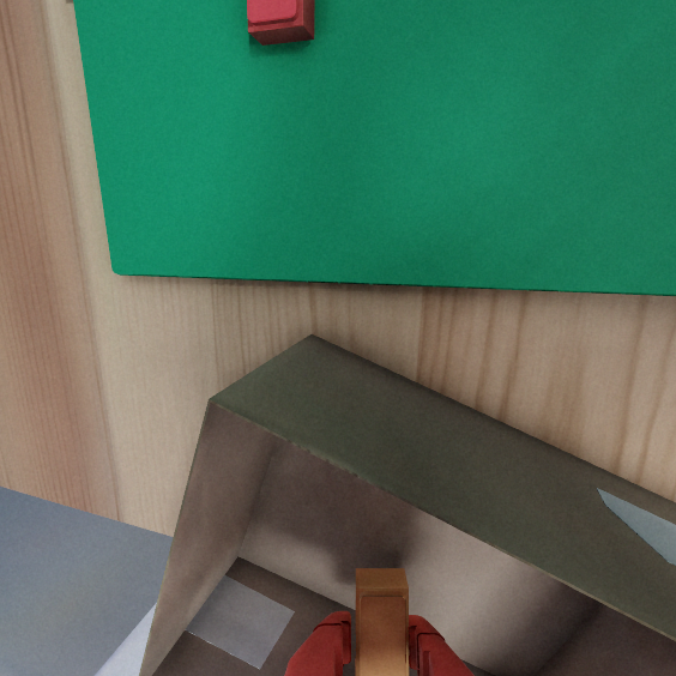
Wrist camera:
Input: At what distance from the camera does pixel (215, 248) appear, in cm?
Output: 12.7 cm.
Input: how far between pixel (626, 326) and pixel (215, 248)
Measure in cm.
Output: 12.6 cm.
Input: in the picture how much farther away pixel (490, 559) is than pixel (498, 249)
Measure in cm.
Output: 3.2 cm.
